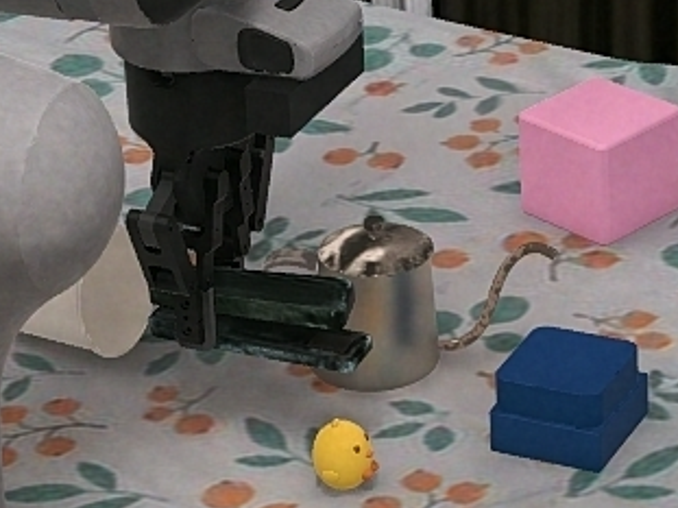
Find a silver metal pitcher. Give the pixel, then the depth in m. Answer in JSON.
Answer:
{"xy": [393, 310], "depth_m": 2.318}

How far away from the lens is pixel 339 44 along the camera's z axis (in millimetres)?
2151

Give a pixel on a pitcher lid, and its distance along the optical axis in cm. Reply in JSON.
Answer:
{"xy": [402, 243], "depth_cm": 232.9}

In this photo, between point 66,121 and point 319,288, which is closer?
point 66,121

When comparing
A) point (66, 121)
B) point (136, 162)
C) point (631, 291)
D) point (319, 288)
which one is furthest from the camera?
point (136, 162)

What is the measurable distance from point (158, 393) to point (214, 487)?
0.366ft

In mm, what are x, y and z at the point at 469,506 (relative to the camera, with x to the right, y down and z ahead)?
(70, 135, 2220)

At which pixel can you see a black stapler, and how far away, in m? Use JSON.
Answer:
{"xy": [247, 321], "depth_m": 2.266}

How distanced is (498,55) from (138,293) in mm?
412

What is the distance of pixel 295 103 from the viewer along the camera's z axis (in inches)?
84.19

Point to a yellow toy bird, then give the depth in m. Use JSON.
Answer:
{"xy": [332, 458], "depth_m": 2.225}

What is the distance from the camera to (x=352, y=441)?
222.8 cm

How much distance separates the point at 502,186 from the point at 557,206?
0.226 feet

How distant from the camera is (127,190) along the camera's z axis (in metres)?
2.575

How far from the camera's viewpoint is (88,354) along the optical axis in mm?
2391

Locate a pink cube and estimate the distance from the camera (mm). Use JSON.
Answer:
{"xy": [607, 188], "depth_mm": 2460}

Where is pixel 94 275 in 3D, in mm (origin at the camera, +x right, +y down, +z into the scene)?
(-142, 13, 2423)

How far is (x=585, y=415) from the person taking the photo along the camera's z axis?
7.335ft

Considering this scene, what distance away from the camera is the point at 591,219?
2475 mm

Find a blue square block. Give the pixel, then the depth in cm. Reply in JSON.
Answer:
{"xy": [543, 415], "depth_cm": 224.8}

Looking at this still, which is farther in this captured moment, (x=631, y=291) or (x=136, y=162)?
(x=136, y=162)

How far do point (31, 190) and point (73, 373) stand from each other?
623mm

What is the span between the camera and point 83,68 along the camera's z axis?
8.980 feet
